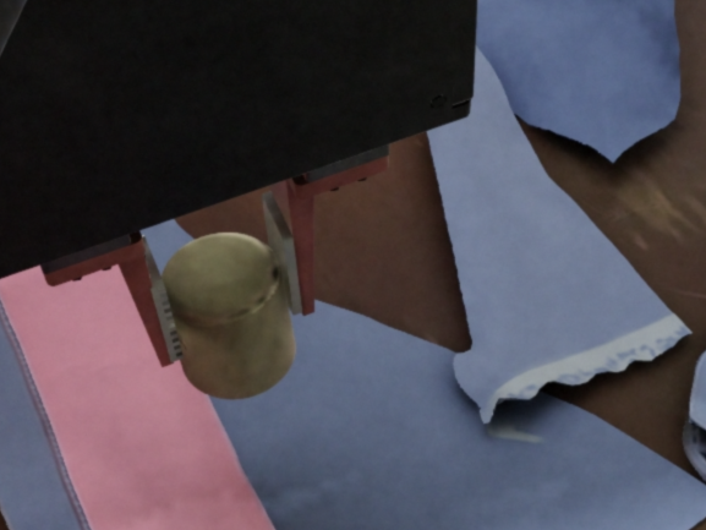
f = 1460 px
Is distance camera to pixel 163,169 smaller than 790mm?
Yes.

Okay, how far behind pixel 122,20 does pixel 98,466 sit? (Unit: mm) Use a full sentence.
The additional distance from the camera to pixel 98,466, beyond pixel 122,20, is 198mm.

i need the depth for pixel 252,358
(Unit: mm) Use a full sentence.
Relative to the camera, pixel 252,358 sits at a depth of 437mm.

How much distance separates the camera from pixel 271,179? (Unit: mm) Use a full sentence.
The estimated depth of pixel 271,179 from the camera is 369mm.

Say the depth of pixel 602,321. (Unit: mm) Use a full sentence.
The depth at pixel 602,321 is 559mm.

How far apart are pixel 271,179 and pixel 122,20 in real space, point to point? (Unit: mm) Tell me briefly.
Straight-line distance, pixel 271,179 to pixel 122,20: 73mm.

